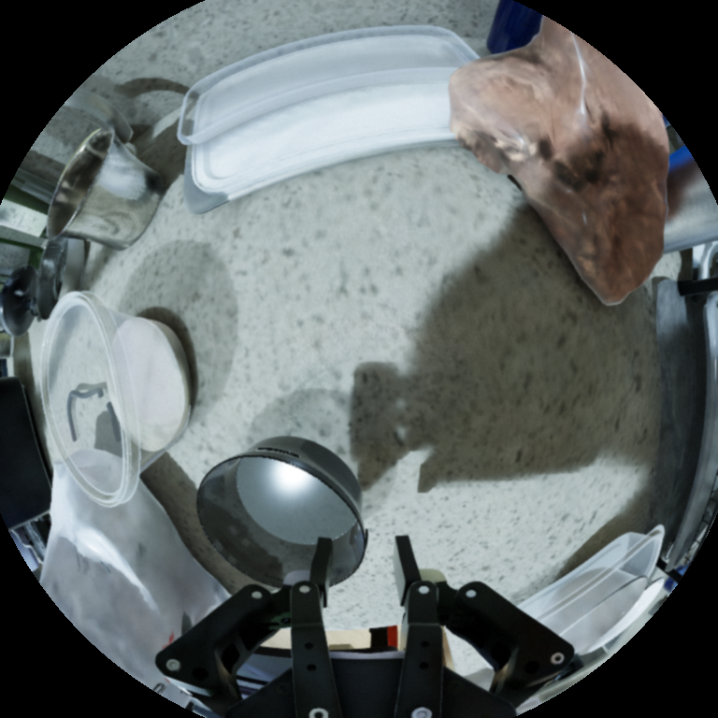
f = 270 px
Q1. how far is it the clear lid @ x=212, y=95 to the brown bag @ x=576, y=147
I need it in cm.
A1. 31.0cm.

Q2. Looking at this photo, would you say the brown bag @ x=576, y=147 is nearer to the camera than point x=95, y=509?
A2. Yes.

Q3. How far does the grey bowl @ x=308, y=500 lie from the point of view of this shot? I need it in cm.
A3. 16.7cm.

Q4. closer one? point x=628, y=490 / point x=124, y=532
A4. Point x=124, y=532.

